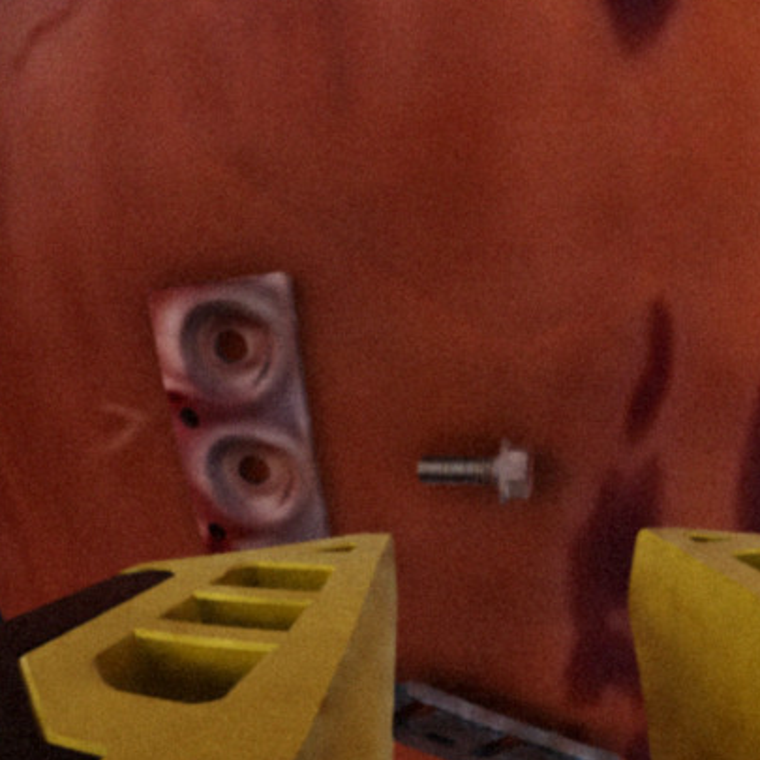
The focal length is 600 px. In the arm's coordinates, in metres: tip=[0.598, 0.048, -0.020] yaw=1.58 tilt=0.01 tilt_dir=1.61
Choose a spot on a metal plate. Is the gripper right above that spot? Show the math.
Metal plate: pixel (261, 396)
Where the gripper would land: (502, 479)
Error right in the image: about -0.044 m
Error up in the image: about 0.013 m
Image right, in the arm's axes = (cos(yaw), sin(yaw)) = (cos(1.58), sin(1.58)) = (-0.009, 1.000)
Image up, in the arm's axes = (-sin(yaw), cos(yaw)) = (-1.000, -0.009)
Move = error right * image right + error up * image up = -0.044 * (-0.009, 1.000) + 0.013 * (-1.000, -0.009) = (-0.013, -0.044) m
Target = tip + move = (0.598, 0.048) + (-0.013, -0.044) = (0.585, 0.004) m
Distance to move = sqrt((-0.013)^2 + (-0.044)^2) = 0.046 m
Lined up (within 0.02 m)? 0.046 >= 0.02, so no
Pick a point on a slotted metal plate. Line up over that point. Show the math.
Slotted metal plate: pixel (537, 759)
Where the gripper would land: (502, 479)
Error right in the image: about 0.014 m
Error up in the image: about -0.088 m
Image right, in the arm's axes = (cos(yaw), sin(yaw)) = (cos(1.58), sin(1.58)) = (-0.009, 1.000)
Image up, in the arm's axes = (-sin(yaw), cos(yaw)) = (-1.000, -0.009)
Move = error right * image right + error up * image up = 0.014 * (-0.009, 1.000) + (-0.088) * (-1.000, -0.009) = (0.088, 0.015) m
Target = tip + move = (0.598, 0.048) + (0.088, 0.015) = (0.686, 0.063) m
Distance to move = sqrt(0.088^2 + 0.015^2) = 0.089 m
Lined up before the move (within 0.02 m)? 0.089 >= 0.02, so no
